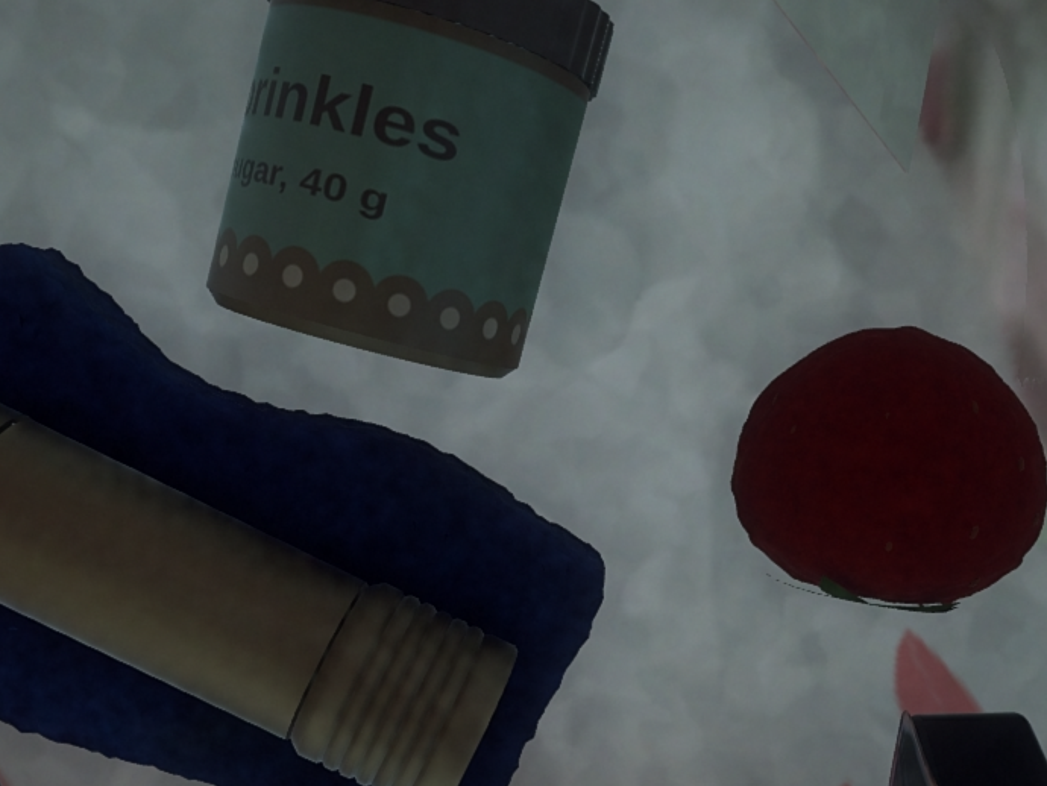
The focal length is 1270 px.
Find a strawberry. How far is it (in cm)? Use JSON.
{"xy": [950, 493], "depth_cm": 16.9}
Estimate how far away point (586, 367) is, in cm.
21.3
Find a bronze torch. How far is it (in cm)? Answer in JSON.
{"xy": [120, 563], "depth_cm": 17.2}
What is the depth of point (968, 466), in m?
0.170
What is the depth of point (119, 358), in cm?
19.3
